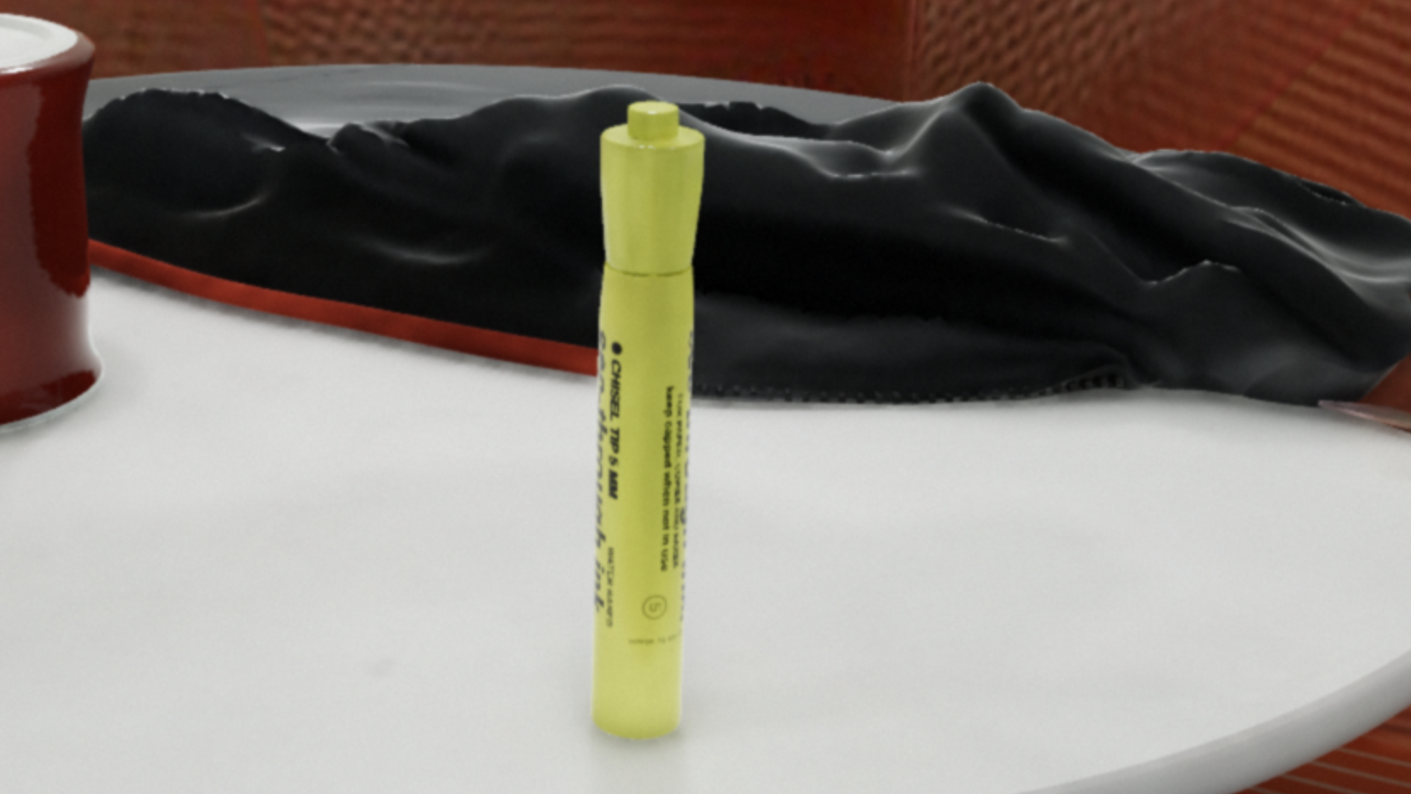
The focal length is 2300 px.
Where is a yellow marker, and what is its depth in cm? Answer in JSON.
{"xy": [643, 309], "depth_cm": 40.9}
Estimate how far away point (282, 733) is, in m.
0.43
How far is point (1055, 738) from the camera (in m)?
0.43
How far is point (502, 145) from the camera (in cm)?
67.6
